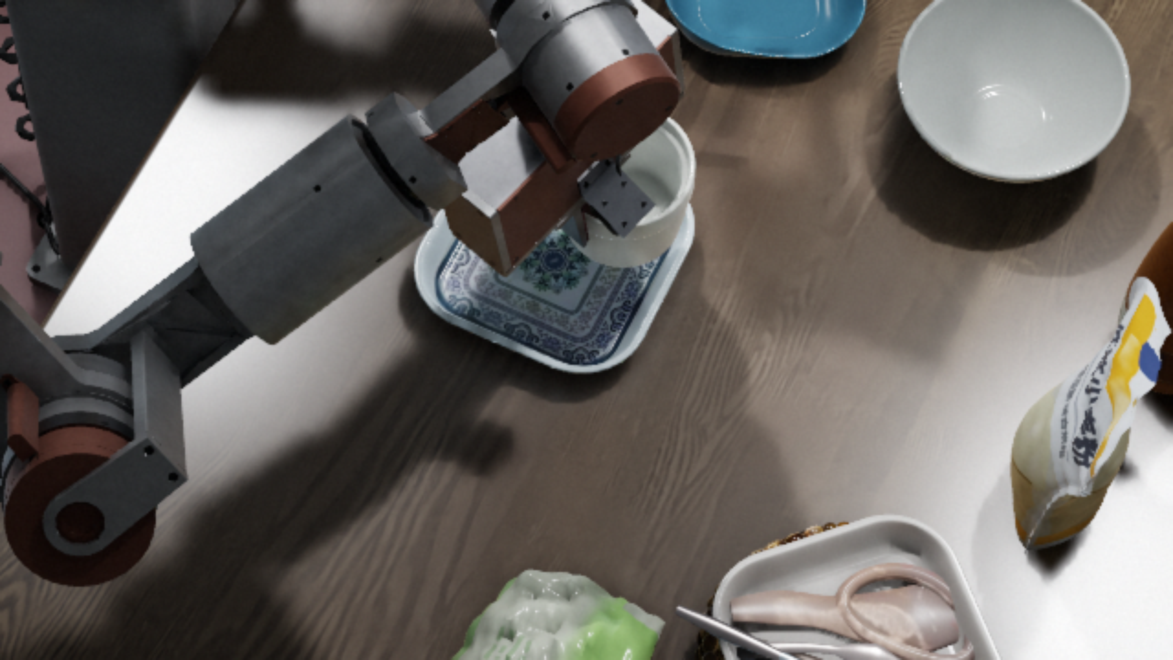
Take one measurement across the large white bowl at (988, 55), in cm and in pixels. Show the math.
Real span ≈ 14.3 cm
Edge pixels: (900, 91), (1130, 91)
Span in the image = 1130 - 900 = 230 px
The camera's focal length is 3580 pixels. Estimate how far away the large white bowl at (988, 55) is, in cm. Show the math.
Distance = focal length · real span / span in the image = 3580 · 14.3 / 230 = 222.6 cm
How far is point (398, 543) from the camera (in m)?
2.130
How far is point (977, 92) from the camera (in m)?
2.271
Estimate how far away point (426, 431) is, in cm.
216.3
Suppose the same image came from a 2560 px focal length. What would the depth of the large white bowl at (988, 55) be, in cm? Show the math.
Distance = focal length · real span / span in the image = 2560 · 14.3 / 230 = 159.2 cm
